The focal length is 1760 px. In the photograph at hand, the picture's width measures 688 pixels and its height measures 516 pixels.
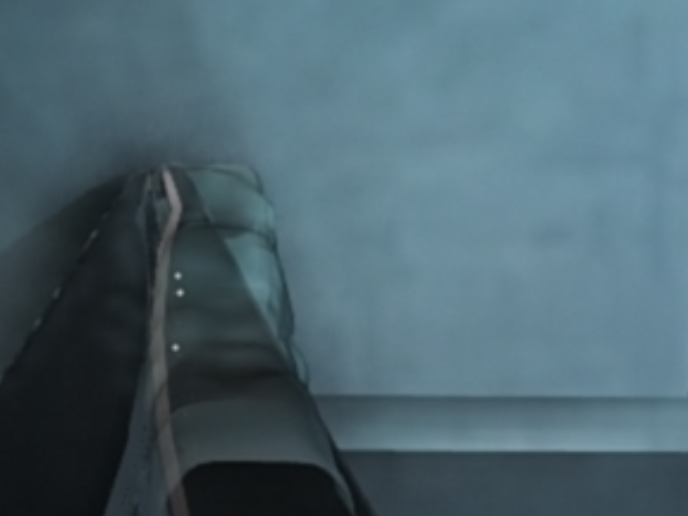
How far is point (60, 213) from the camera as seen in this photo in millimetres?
113

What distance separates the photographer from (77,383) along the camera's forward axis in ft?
0.29

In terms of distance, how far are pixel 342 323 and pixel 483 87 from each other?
18mm

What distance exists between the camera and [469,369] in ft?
0.39

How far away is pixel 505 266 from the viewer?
11.6 centimetres

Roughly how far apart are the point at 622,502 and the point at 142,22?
0.184 feet

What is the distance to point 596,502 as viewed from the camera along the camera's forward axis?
13.8 cm

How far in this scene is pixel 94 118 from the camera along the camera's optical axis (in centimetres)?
11.0

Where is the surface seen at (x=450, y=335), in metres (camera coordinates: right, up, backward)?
(0.007, -0.005, -0.118)

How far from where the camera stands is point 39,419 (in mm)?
87

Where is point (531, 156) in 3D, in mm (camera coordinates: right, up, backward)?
(12, 7, -113)

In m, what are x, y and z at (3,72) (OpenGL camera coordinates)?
(-0.021, 0.012, -0.109)

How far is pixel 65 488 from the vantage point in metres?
0.08

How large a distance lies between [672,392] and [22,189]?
0.149ft

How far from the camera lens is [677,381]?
12.0 centimetres
